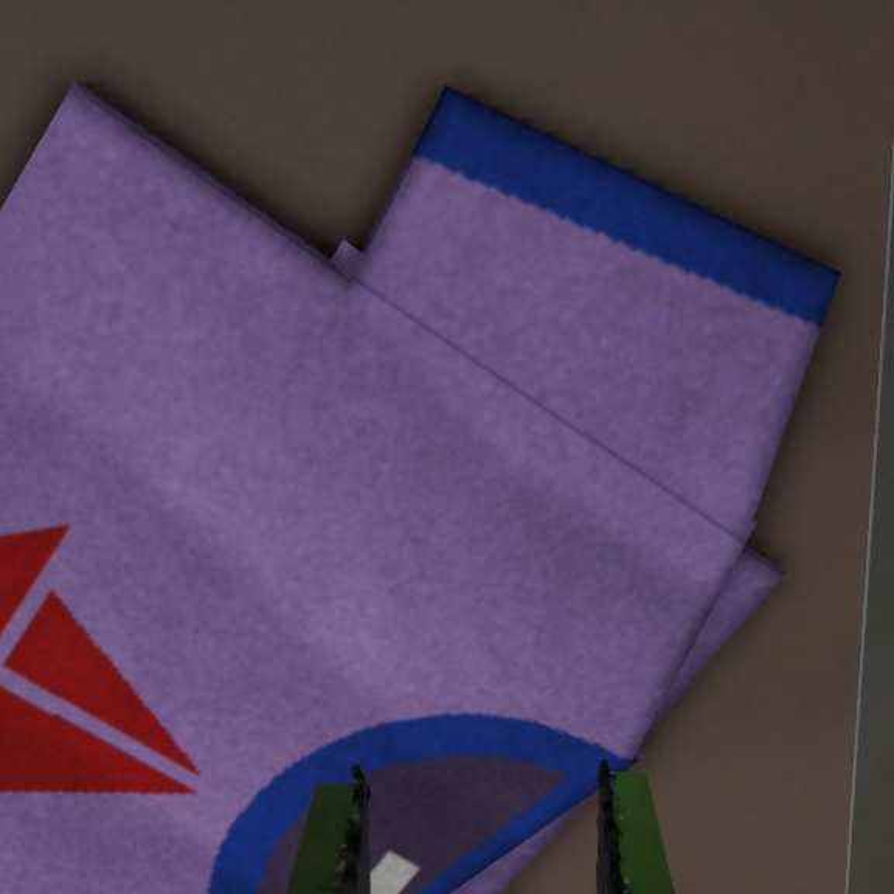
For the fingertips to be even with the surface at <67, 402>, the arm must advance fifteen centimetres.
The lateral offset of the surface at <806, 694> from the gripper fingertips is nine centimetres right.
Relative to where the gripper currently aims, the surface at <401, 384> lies two centimetres left and three centimetres up.
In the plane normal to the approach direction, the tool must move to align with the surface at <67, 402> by eleven centimetres left and three centimetres up.
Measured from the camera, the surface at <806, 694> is thirty-four centimetres away.
